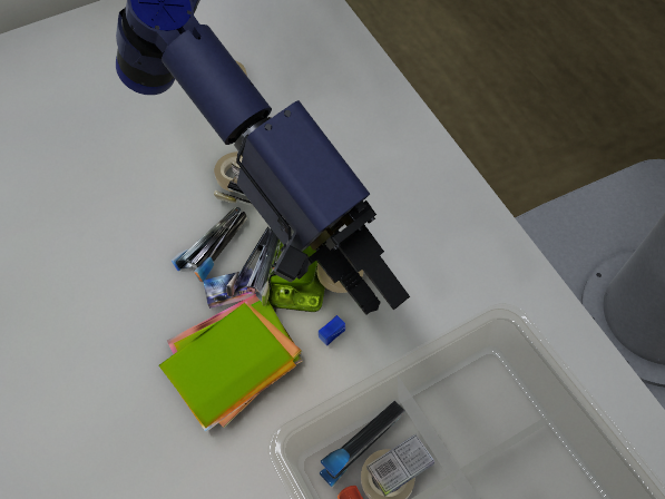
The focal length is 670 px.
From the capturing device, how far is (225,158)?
0.77 metres

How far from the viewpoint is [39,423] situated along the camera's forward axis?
0.62m

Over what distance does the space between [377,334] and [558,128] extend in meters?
1.28

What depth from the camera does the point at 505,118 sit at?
1.77 meters

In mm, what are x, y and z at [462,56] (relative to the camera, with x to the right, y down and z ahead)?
(368, -546, 1899)

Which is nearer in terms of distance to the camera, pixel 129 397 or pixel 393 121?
pixel 129 397

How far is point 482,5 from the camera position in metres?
2.01

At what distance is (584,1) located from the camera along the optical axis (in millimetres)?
1998

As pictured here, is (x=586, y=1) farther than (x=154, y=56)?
Yes

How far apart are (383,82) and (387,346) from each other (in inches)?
13.99

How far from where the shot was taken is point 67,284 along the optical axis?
703mm

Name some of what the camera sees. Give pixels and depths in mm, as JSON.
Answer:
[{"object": "stapler", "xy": [269, 240], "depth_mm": 705}]

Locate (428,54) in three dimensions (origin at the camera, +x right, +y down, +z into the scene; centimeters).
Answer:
(27.2, -55.5, 190.8)

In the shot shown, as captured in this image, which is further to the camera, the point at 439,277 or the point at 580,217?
the point at 580,217

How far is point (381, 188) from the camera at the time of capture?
29.64 inches

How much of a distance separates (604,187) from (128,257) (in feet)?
2.99

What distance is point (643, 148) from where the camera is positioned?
1704 mm

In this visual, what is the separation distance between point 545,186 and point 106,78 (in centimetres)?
114.0
